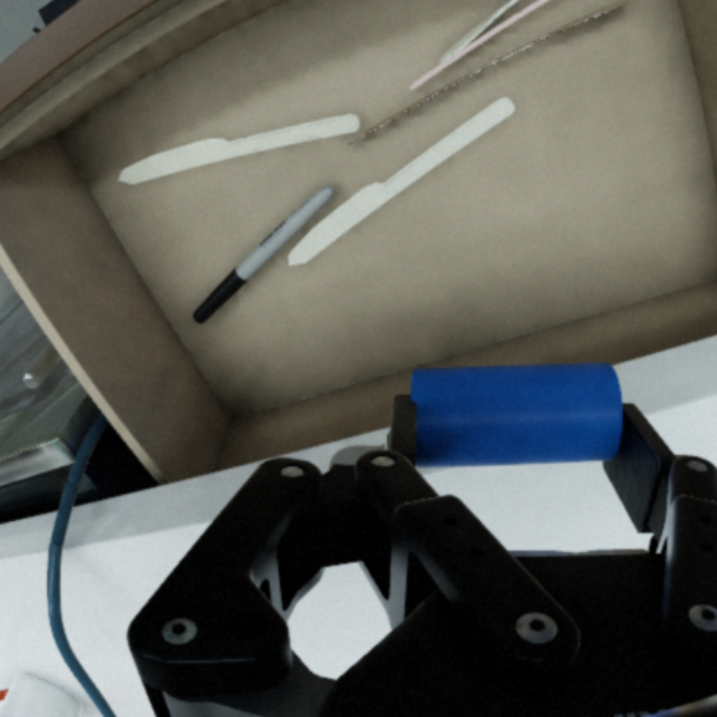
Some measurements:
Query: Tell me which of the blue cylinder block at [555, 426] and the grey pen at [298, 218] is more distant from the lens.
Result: The grey pen.
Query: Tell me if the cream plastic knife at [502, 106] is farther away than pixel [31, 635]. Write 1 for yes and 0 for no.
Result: 0
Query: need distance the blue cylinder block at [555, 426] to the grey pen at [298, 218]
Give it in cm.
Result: 24.5cm.
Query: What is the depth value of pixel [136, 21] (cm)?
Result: 19.8cm.
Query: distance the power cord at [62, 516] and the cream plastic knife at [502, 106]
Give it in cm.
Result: 34.5cm.
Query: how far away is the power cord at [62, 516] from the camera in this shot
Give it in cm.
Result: 30.2cm.
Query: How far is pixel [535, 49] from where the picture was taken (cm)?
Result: 28.8cm.
